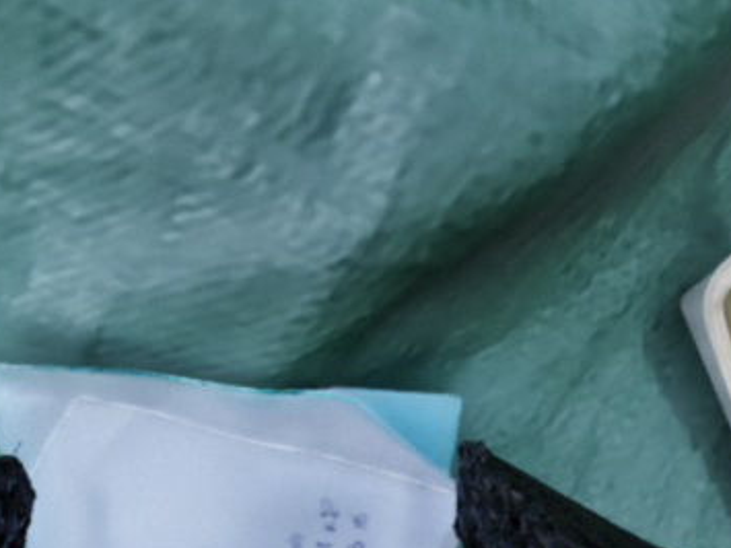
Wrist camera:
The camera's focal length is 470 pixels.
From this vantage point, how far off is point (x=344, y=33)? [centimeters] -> approx. 10.5 cm
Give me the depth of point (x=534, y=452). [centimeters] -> approx. 16.5 cm
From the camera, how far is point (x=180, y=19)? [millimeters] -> approx. 98 mm
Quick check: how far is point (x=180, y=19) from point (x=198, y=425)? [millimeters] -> approx. 98 mm
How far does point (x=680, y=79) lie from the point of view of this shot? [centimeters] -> approx. 12.5 cm
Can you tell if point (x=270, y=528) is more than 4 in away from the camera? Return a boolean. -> true
